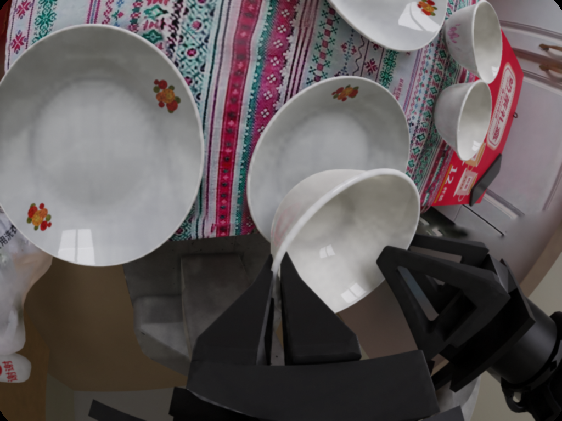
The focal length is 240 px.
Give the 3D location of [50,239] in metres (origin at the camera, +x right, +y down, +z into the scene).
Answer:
(-0.190, 0.024, 0.129)

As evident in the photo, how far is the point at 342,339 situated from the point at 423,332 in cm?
10.0

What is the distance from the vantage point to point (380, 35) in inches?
6.00

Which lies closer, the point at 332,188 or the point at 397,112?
the point at 332,188

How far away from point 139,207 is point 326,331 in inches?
6.76

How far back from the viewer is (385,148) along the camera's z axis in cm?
23.2

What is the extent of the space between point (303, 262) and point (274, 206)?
0.066 meters

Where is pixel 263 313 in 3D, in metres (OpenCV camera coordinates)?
(-0.006, 0.035, 0.076)

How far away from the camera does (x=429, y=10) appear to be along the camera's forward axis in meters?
0.148

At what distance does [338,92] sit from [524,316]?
20.1 centimetres

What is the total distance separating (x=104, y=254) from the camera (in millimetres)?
158

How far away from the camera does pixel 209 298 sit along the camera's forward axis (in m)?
0.496

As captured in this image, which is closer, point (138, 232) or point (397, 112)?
point (138, 232)

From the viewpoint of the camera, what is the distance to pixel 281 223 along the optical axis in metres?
0.123

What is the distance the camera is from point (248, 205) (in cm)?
18.2

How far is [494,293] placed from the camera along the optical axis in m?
0.084

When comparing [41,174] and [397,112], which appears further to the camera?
[397,112]
